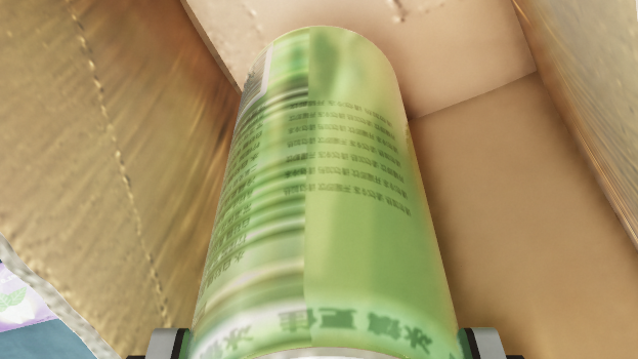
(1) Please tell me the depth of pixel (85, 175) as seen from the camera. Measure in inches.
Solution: approx. 6.4 inches
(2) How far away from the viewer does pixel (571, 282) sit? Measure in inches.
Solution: approx. 6.9 inches
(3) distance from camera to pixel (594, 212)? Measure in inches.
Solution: approx. 7.4 inches
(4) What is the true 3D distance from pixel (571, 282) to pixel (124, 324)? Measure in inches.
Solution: approx. 4.9 inches
